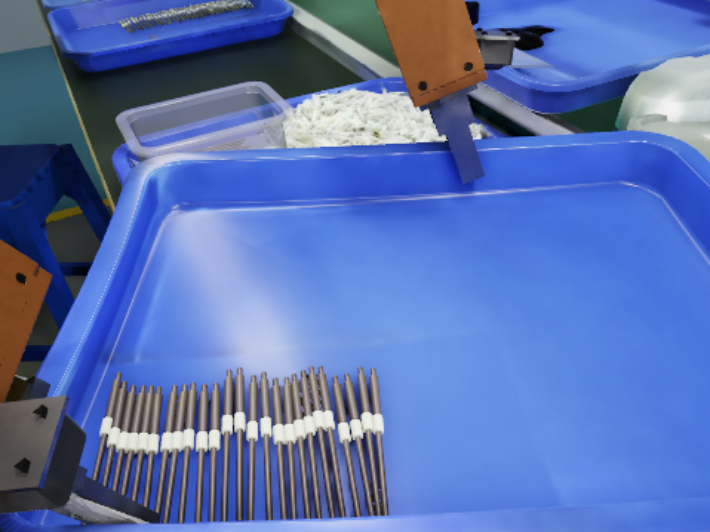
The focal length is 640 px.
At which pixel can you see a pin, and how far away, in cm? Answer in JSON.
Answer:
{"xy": [239, 414], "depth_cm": 31.4}

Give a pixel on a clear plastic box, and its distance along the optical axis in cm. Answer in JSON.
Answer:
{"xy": [154, 116], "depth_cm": 73.9}

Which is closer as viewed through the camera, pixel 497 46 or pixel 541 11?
pixel 497 46

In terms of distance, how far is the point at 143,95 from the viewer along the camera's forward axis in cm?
95.8

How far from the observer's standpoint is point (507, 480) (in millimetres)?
286

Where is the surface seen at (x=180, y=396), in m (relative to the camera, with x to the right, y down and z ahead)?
(-0.089, 0.066, 0.326)

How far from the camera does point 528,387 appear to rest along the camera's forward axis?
329mm

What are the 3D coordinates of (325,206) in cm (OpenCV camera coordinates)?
(-2.2, -4.3, 47.1)

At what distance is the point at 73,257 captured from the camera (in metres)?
1.97

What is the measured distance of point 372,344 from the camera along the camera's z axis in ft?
1.18

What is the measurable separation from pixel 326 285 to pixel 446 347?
90mm

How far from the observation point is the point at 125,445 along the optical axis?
0.997 feet

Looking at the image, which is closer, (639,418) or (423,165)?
(639,418)

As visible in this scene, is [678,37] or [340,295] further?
[678,37]

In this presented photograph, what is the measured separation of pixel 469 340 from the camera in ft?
1.18

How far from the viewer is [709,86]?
54.6cm

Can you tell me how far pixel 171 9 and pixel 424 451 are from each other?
1201 mm

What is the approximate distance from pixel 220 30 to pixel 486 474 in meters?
0.96

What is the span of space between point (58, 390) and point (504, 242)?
281 millimetres
